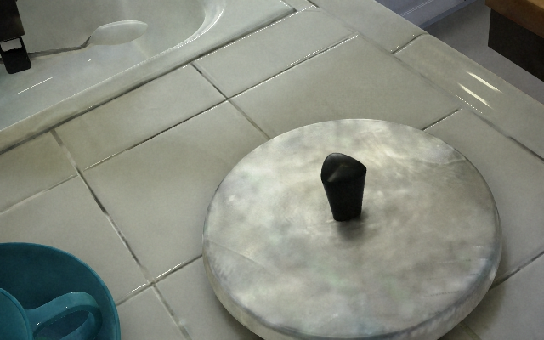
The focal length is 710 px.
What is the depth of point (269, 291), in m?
0.341
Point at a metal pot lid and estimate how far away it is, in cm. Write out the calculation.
Position in the image: (340, 234)
Opposite edges: (203, 229), (502, 229)
Size in the image = 502 - 203 = 299 px
Actual size ≈ 15.3 cm
Depth = focal length · actual size / size in the image = 710 · 15.3 / 299 = 36.3 cm
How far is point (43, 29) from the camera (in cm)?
86.5
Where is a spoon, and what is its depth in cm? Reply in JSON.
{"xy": [115, 35], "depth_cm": 65.3}
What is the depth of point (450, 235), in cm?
34.9
